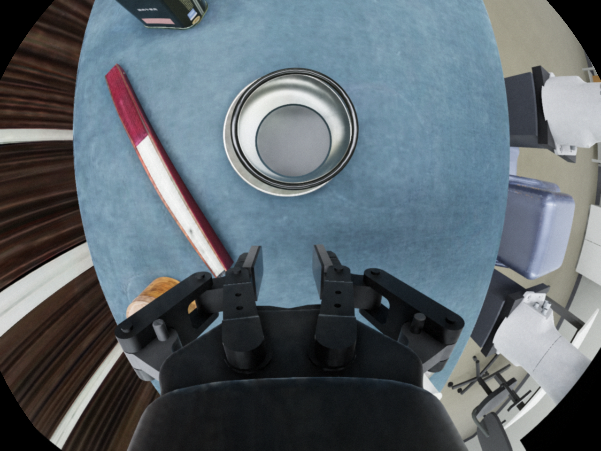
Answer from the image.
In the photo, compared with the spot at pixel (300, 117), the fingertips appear lower.
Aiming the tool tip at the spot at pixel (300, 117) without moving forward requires 0.02 m right and 0.12 m up.
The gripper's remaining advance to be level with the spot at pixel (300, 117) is 0.11 m.
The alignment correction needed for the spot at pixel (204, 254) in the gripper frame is 0.10 m left and 0.03 m down.
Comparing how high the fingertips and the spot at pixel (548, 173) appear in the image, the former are lower.
